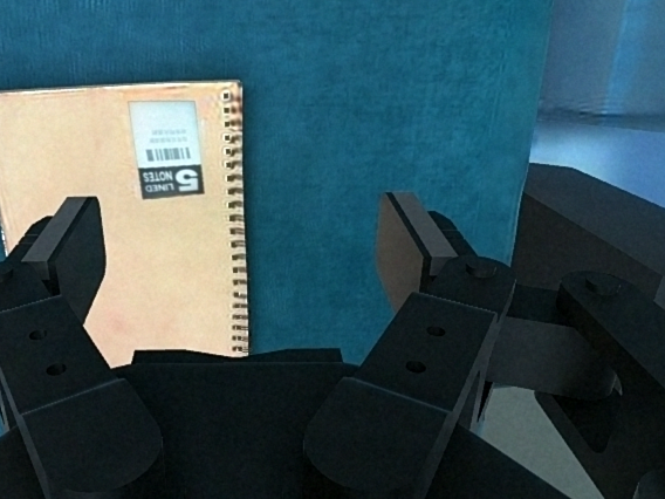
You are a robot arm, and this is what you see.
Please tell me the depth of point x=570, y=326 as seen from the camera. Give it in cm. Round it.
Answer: Close to 11 centimetres.
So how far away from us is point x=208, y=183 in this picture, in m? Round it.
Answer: That's 0.36 metres.
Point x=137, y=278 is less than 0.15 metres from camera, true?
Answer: Nope
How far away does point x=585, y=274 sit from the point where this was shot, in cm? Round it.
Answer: 12 centimetres, roughly.
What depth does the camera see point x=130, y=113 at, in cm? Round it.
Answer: The depth is 33 centimetres.
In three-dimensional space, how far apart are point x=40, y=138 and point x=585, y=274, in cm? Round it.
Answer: ~30 centimetres
